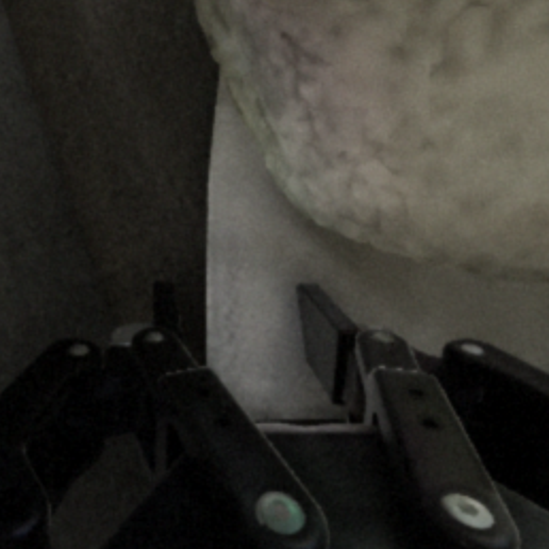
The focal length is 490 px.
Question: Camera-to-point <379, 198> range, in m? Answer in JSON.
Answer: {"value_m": 0.13}

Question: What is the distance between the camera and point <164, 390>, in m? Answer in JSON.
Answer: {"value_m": 0.10}

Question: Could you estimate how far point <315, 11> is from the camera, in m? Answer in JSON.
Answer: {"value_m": 0.10}

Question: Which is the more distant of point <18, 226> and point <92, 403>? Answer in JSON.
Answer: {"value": "point <18, 226>"}

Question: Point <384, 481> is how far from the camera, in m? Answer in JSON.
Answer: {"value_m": 0.09}

